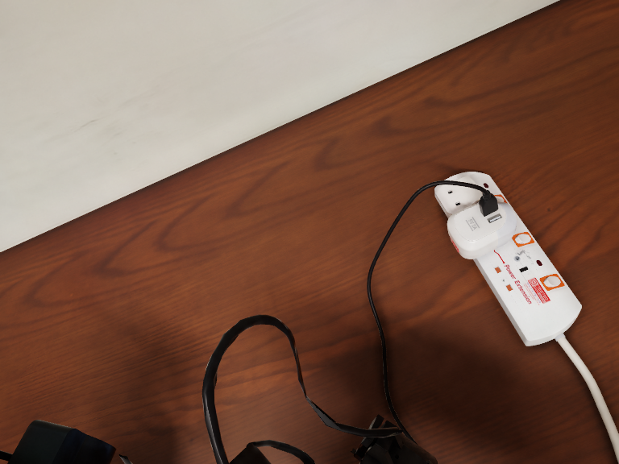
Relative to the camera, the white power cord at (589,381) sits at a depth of 484 millimeters.
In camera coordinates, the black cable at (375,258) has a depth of 540 millimeters.
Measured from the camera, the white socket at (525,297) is 516 millimeters away.
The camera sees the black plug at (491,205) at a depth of 517 millimeters.
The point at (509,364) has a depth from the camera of 516 millimeters.
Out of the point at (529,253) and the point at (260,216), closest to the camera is the point at (529,253).
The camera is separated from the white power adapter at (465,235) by 528 millimeters.
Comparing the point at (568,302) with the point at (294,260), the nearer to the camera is the point at (568,302).
